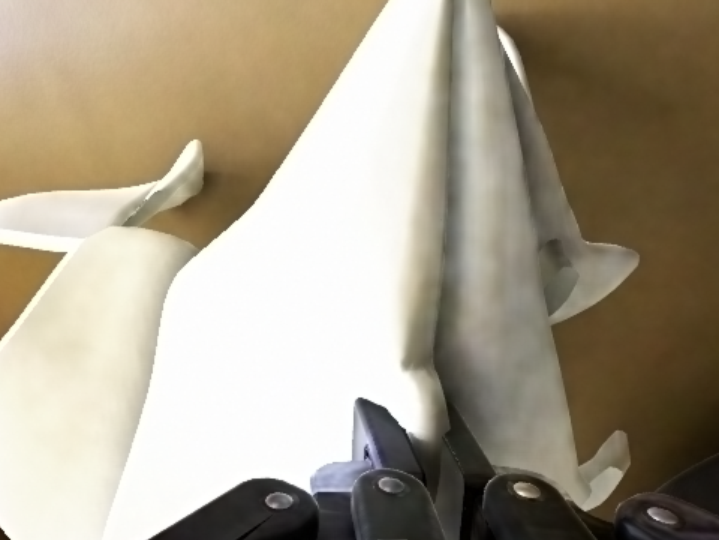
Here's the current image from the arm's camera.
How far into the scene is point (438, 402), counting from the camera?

15.2 cm

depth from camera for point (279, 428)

19.2 cm

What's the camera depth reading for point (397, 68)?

13.8 cm

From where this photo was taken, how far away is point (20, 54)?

30.4 cm

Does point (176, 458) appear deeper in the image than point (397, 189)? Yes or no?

Yes

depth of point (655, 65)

24.9 cm

